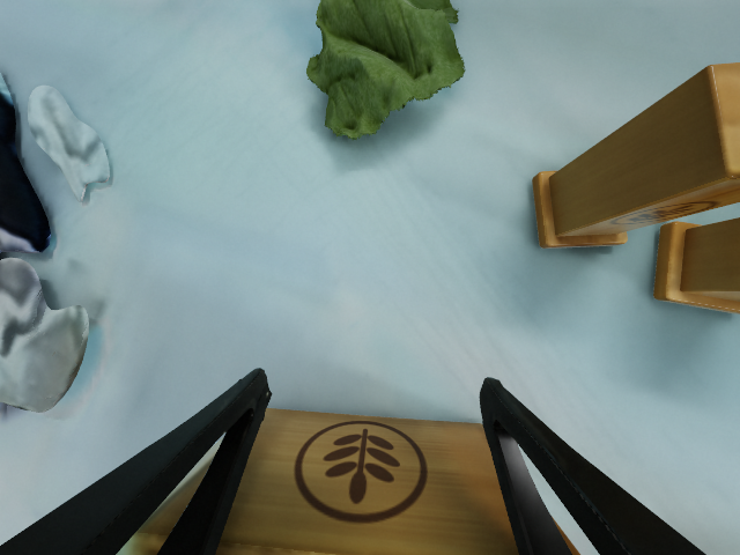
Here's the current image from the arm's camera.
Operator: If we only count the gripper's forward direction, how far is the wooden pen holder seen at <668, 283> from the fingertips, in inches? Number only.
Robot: 2.9
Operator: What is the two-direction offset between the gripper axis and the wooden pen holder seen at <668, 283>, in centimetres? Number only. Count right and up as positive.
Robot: [+19.3, +1.1]
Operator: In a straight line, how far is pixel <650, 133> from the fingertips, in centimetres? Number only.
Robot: 16.2
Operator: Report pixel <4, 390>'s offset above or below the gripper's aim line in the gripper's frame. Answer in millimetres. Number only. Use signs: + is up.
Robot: -57
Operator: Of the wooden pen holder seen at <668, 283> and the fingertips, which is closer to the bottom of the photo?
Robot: The fingertips
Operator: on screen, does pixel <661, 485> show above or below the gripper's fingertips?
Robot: Below
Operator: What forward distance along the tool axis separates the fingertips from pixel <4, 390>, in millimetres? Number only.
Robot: 21
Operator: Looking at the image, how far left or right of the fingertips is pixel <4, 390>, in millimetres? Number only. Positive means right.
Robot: -256
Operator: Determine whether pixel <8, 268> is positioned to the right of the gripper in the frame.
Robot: No
